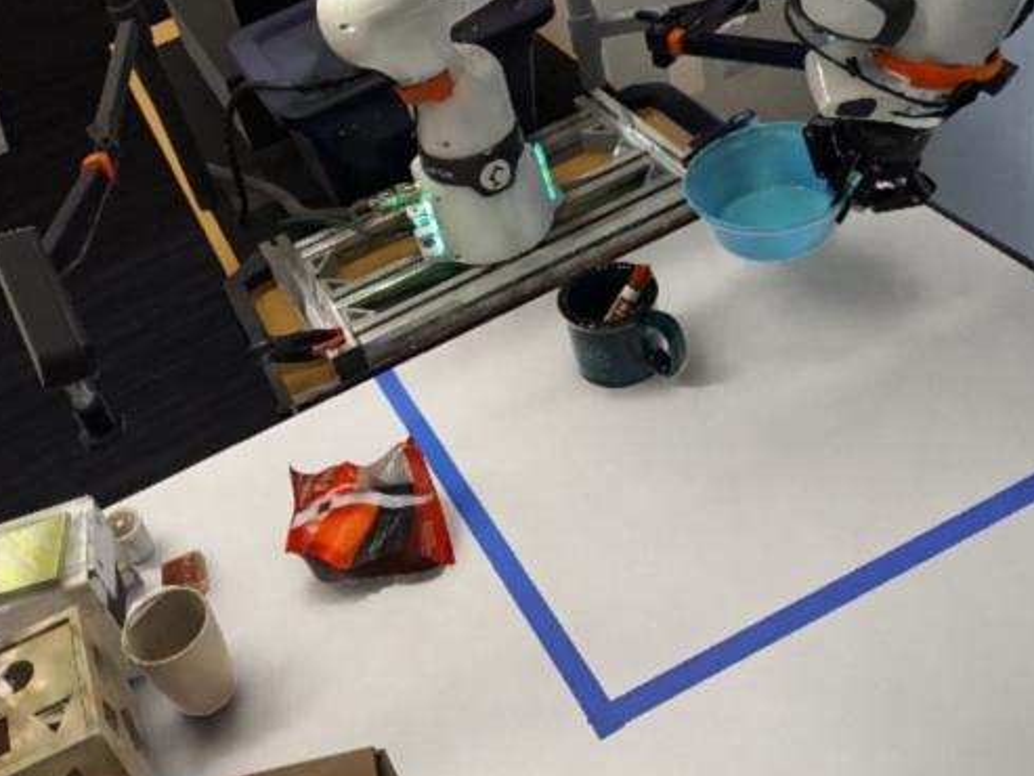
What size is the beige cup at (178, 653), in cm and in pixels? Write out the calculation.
True size ≈ 11.8 cm
Edge pixels: (148, 593), (208, 712)
Apparent size = √((208 − 148)² + (712 − 593)²) = 133 px
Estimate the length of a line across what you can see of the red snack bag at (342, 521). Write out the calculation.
True size ≈ 14.9 cm
Edge pixels: (287, 535), (438, 498)
Apparent size = √((438 − 287)² + (535 − 498)²) = 155 px
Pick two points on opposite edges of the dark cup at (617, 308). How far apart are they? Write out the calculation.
True size ≈ 13.2 cm
Edge pixels: (603, 262), (640, 383)
Apparent size = √((640 − 603)² + (383 − 262)²) = 127 px
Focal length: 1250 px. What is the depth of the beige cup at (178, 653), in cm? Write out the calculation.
Depth = focal length × true size ÷ apparent size = 1250 × 11.8 ÷ 133 = 110.9 cm
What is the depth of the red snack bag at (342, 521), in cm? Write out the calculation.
Depth = focal length × true size ÷ apparent size = 1250 × 14.9 ÷ 155 = 120.2 cm
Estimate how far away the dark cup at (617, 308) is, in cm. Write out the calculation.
Depth = focal length × true size ÷ apparent size = 1250 × 13.2 ÷ 127 = 129.9 cm
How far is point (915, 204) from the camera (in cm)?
114.9
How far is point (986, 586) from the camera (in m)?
1.01
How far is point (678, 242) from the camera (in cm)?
146.6
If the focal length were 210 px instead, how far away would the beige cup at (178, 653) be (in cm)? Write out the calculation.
Depth = focal length × true size ÷ apparent size = 210 × 11.8 ÷ 133 = 18.6 cm
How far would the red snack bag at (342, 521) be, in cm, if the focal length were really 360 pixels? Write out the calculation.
Depth = focal length × true size ÷ apparent size = 360 × 14.9 ÷ 155 = 34.6 cm
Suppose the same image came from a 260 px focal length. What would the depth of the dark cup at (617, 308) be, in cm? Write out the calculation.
Depth = focal length × true size ÷ apparent size = 260 × 13.2 ÷ 127 = 27.0 cm
